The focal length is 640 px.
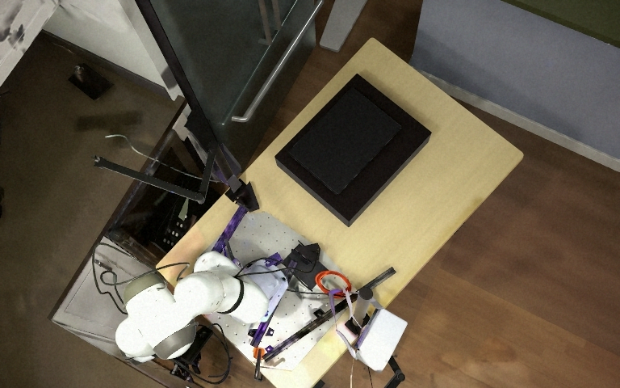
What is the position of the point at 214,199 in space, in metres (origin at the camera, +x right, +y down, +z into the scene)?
(-0.450, 0.025, 3.024)

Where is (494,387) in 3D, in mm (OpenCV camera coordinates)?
(845, 886, 2949)

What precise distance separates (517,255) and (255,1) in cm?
173.6

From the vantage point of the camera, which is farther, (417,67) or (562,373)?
(417,67)

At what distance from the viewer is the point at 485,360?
298.7 cm

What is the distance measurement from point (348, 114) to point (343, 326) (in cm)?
74.4

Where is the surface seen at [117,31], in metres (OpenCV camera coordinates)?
(-0.615, -0.517, 2.055)

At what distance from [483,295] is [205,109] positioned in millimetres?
1577

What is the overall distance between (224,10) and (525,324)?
6.492ft

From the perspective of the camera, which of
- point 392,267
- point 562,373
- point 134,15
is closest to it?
point 134,15

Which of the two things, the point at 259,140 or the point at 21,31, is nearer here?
the point at 21,31

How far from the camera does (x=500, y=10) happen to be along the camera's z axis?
103.35 inches

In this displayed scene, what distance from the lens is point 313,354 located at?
2.17 metres

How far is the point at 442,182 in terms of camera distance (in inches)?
91.98

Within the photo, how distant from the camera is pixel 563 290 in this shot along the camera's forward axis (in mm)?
3068

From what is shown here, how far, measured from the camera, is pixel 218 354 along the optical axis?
10.009 ft

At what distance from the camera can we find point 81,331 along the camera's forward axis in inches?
97.71

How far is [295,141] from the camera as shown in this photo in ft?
7.55

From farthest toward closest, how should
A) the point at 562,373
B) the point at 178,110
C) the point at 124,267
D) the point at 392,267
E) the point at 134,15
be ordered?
the point at 562,373 → the point at 124,267 → the point at 178,110 → the point at 392,267 → the point at 134,15

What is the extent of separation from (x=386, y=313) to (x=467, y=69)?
1654 millimetres

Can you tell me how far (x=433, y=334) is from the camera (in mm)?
3034

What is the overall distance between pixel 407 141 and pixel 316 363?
0.83 metres

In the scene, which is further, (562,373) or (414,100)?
(562,373)
